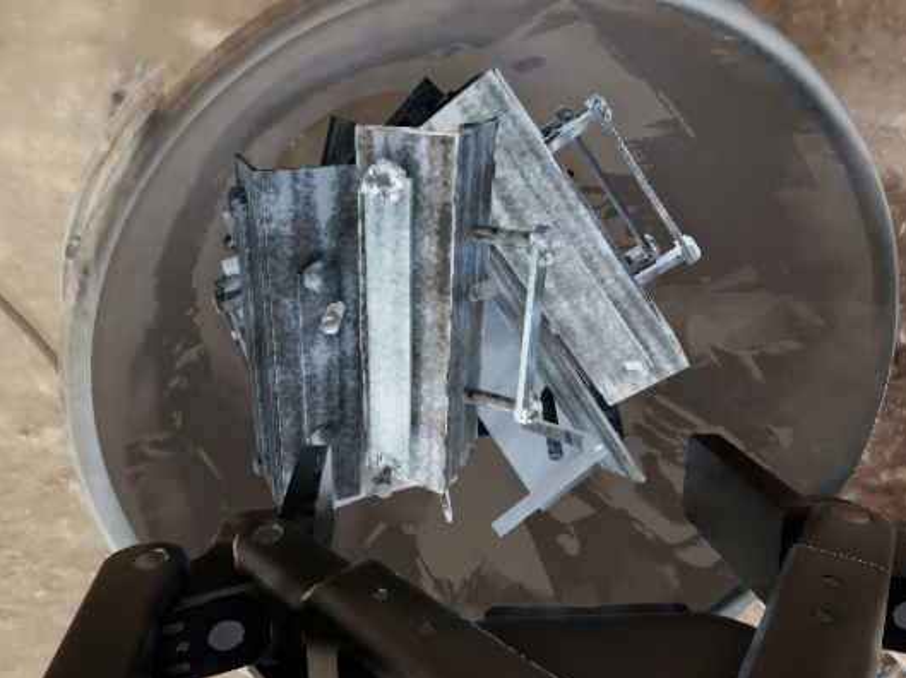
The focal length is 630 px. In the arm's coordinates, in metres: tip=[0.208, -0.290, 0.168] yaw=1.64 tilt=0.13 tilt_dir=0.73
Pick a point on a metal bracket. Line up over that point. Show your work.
Metal bracket: at (648, 250)
Going straight down, the gripper lands at: (429, 313)
Offset right in the image ≈ 0.130 m
Offset up in the image ≈ 0.008 m
Image right, in the arm's axes = (cos(yaw), sin(yaw)) = (cos(1.64), sin(1.64)) = (-0.069, 0.998)
Image up, in the arm's axes = (-sin(yaw), cos(yaw)) = (-0.998, -0.069)
Move = offset right × image right + offset up × image up = 0.130 × (-0.069, 0.998) + 0.008 × (-0.998, -0.069) = (-0.017, 0.129) m
Target = tip + move = (0.208, -0.290) + (-0.017, 0.129) = (0.191, -0.161) m
Distance to move = √((-0.017)² + 0.129²) = 0.130 m
Lined up before moving (within 0.02 m)? 0.130 ≥ 0.02, so no
